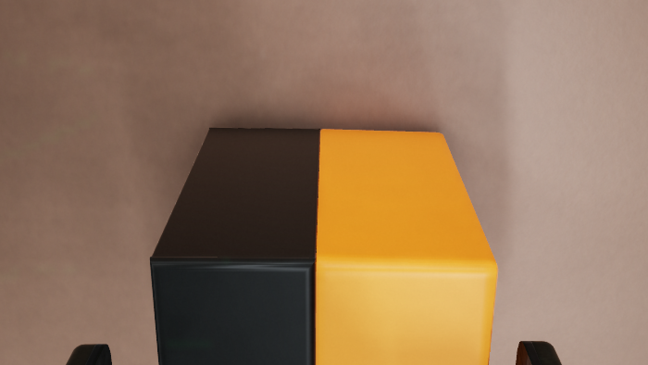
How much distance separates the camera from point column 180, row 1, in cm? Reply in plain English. The depth of point column 180, row 1 is 20.4cm.
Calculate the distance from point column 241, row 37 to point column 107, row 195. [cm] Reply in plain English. Going straight from point column 241, row 37 to point column 107, row 195 covers 5.9cm.
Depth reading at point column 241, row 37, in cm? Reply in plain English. Seen from the camera, point column 241, row 37 lies at a depth of 20.7cm.
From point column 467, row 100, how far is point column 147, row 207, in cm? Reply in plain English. The real-world distance between point column 467, row 100 and point column 147, row 207 is approximately 9.4cm.
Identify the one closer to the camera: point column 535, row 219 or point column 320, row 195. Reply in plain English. The nearer to the camera, of point column 535, row 219 and point column 320, row 195, is point column 320, row 195.
